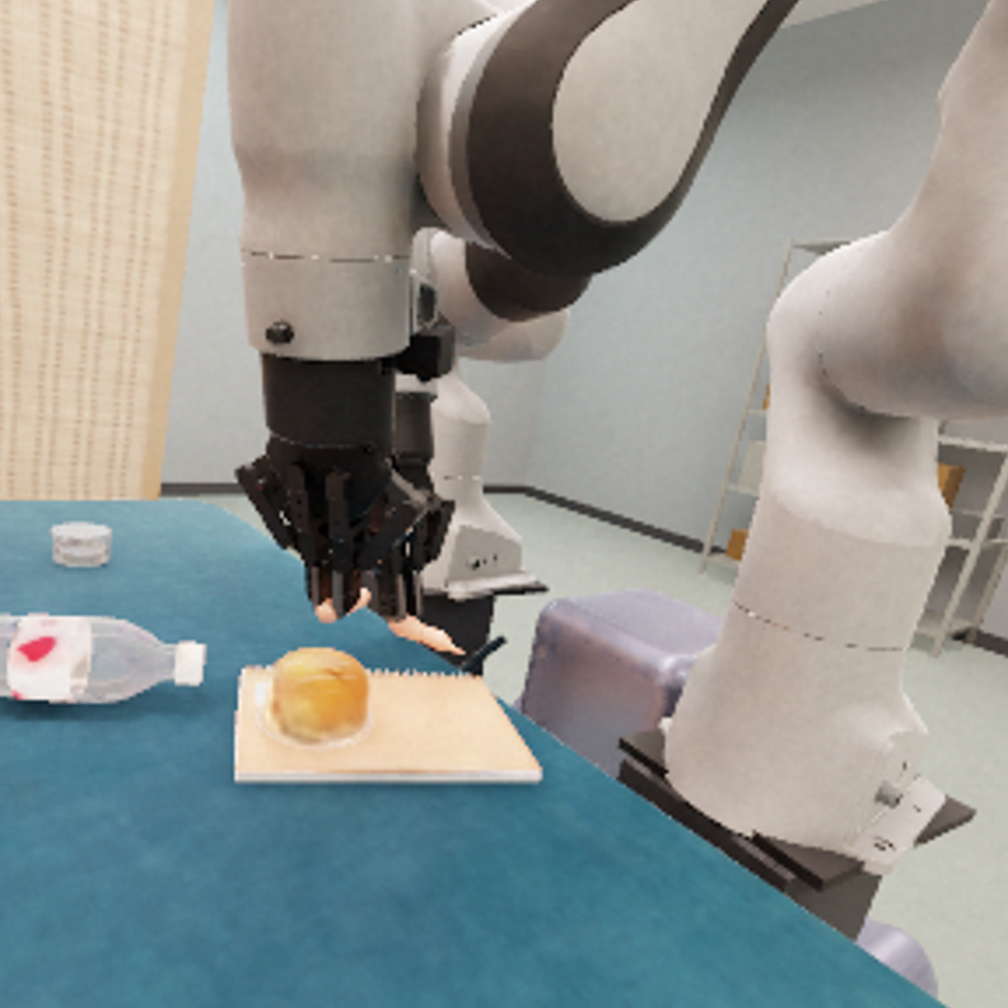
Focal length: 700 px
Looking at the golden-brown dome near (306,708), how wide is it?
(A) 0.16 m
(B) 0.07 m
B
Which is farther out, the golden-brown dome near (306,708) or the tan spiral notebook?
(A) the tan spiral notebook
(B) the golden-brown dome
A
